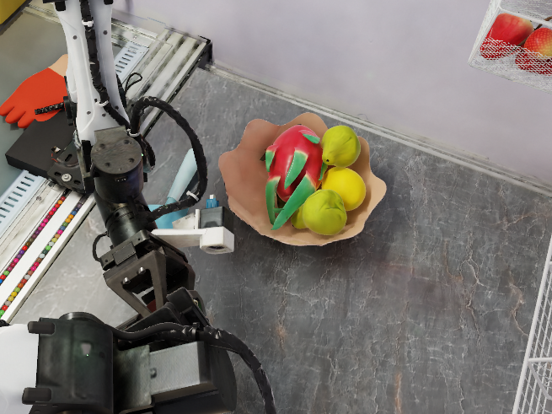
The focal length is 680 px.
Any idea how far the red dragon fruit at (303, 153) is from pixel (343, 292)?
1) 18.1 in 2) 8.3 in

2) 8.3 in

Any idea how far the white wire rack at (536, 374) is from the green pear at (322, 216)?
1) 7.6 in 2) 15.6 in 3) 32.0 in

2) 15.6 in

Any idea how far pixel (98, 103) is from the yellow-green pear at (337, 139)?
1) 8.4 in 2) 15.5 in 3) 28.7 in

2) 15.5 in

